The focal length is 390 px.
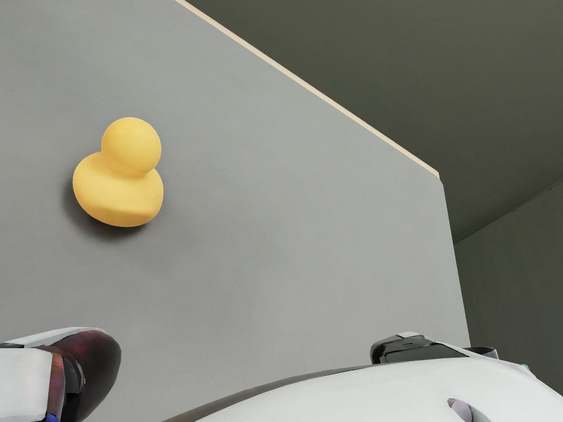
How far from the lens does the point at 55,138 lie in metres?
0.304

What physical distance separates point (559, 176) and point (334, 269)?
1.461 meters

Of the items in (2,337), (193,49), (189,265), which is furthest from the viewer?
(193,49)

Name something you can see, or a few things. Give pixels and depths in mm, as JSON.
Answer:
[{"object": "yellow duck", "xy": [106, 183], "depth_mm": 263}]

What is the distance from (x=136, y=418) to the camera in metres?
0.218

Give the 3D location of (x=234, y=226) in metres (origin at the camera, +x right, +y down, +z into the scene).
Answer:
(-0.043, 0.014, 0.351)

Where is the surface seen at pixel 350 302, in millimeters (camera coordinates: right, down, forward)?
(65, 88, 371)

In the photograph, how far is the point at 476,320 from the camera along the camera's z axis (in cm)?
138.5

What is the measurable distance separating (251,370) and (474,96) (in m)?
1.382

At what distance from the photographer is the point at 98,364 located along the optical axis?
125 millimetres

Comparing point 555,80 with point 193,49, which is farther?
point 555,80

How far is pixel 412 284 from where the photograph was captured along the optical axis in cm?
44.3

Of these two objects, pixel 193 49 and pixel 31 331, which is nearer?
pixel 31 331

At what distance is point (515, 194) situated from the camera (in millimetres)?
1557

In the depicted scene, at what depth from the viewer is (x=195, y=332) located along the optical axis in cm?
27.0

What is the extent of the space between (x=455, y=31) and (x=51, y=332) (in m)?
1.430

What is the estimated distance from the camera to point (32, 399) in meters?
0.072

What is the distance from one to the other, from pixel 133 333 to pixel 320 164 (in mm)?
315
